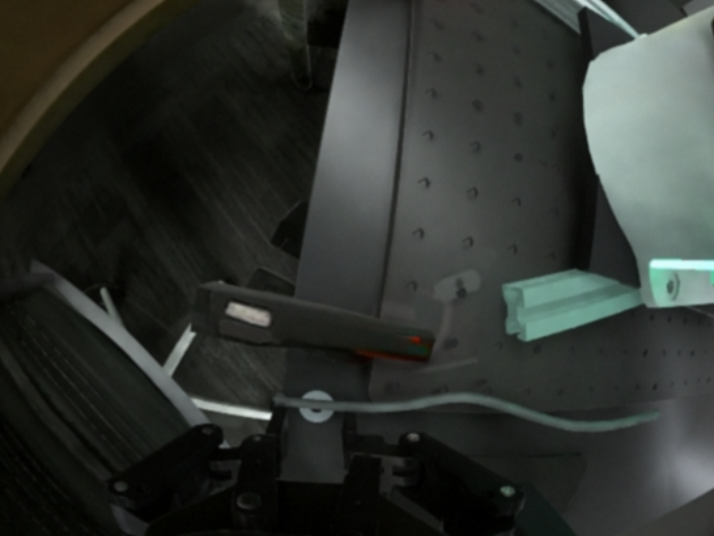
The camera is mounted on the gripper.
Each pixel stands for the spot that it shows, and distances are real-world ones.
the spot at pixel (x=500, y=211) ↔ the spot at pixel (x=539, y=381) distance: 98 mm
farther from lens, the spot at pixel (x=539, y=381) or the spot at pixel (x=77, y=335): the spot at pixel (x=77, y=335)
farther from lens, the spot at pixel (x=383, y=187) or the spot at pixel (x=187, y=469): the spot at pixel (x=383, y=187)
